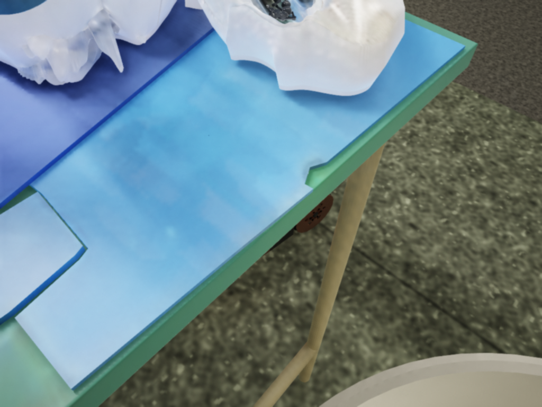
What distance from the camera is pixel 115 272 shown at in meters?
0.242

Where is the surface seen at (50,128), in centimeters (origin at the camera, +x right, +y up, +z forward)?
(-14.8, 5.0, 30.1)

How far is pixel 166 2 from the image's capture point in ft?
1.199

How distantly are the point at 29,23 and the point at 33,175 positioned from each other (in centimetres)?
10.1

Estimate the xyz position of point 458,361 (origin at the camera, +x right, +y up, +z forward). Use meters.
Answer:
(0.177, -0.149, 0.427)

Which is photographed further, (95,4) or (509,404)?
(509,404)

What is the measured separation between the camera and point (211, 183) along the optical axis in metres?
0.281

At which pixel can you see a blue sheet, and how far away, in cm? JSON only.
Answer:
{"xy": [171, 192], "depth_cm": 27.6}

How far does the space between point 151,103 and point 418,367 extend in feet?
1.095

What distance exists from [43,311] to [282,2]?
0.292 m

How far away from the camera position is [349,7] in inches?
12.00

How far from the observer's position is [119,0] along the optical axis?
321 mm

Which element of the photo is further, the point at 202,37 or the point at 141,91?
the point at 202,37

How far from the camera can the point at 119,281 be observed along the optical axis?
239 mm

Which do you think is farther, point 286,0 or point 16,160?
point 286,0

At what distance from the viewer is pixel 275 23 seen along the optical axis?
0.294m

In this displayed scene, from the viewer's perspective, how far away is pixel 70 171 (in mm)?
284
